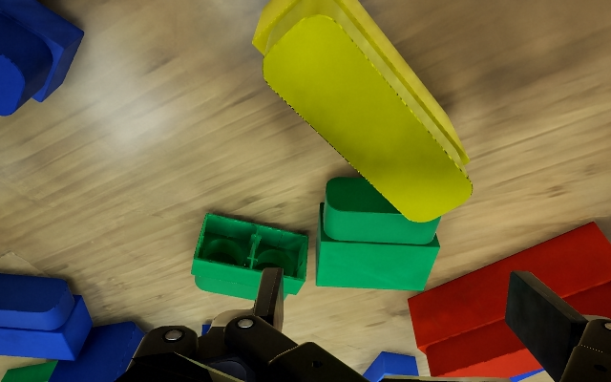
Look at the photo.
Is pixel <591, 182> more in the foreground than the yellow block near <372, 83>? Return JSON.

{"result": false}

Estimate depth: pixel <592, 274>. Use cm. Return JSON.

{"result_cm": 22.1}

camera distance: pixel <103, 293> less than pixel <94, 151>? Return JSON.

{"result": false}

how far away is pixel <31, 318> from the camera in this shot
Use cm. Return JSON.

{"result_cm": 26.3}

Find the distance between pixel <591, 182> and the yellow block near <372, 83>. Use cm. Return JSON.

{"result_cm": 17.0}

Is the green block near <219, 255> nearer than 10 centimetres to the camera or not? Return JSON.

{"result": false}

